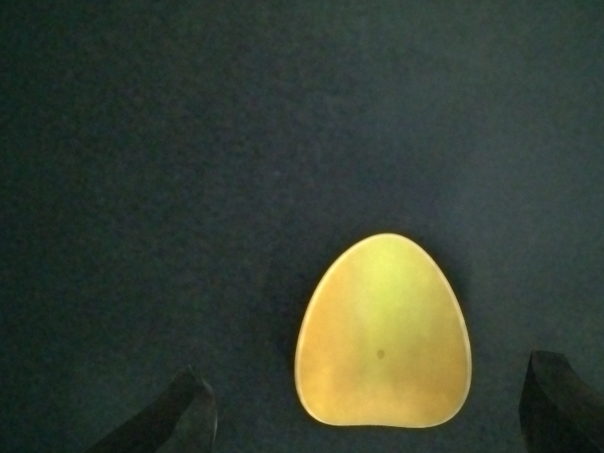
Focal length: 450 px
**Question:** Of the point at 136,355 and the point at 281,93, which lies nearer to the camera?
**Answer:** the point at 281,93

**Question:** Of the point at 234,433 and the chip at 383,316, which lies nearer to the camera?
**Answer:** the chip at 383,316

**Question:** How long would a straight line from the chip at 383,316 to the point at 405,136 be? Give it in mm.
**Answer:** about 37 millimetres

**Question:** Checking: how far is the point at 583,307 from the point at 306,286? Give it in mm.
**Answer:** about 61 millimetres

